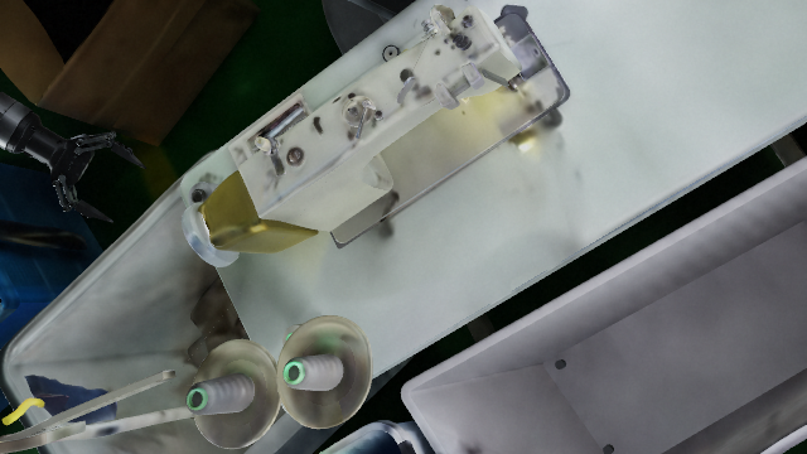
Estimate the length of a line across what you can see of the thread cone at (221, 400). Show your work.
Physical size ≈ 5.0 cm
Opposite edges: (216, 378), (224, 413)
Size in the image = √((224 - 216)² + (413 - 378)²) = 36 px
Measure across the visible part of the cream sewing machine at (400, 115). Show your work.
Physical size ≈ 65.5 cm
Opposite edges: (195, 251), (530, 31)
Size in the image = √((530 - 195)² + (251 - 31)²) = 401 px
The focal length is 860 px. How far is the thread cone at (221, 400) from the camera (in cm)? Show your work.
Depth = focal length · physical size / size in the image = 860 · 5.0 / 36 = 119.4 cm
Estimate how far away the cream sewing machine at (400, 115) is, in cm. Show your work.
Depth = focal length · physical size / size in the image = 860 · 65.5 / 401 = 140.5 cm
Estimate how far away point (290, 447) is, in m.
2.05
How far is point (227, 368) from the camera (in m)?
1.24
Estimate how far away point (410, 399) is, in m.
1.52
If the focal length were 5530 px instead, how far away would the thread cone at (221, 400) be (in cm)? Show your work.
Depth = focal length · physical size / size in the image = 5530 · 5.0 / 36 = 768.1 cm
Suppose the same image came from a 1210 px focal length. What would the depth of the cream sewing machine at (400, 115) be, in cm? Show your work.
Depth = focal length · physical size / size in the image = 1210 · 65.5 / 401 = 197.6 cm
